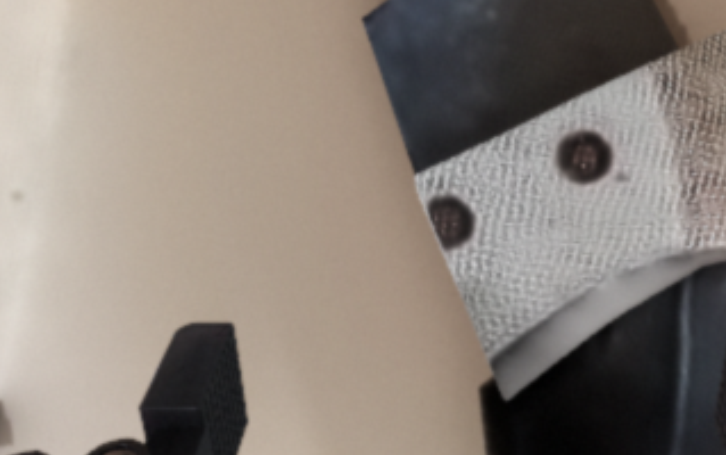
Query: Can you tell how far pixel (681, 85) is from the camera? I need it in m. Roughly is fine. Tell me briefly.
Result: Depth: 0.16m.
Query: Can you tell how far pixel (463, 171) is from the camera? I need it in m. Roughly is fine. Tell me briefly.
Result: Depth: 0.17m.
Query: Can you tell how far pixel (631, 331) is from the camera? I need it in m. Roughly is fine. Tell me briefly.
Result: Depth: 0.16m.
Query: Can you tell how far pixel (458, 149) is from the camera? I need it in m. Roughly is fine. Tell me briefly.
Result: Depth: 0.19m.
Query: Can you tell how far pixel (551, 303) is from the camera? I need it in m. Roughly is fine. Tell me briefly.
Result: Depth: 0.16m.
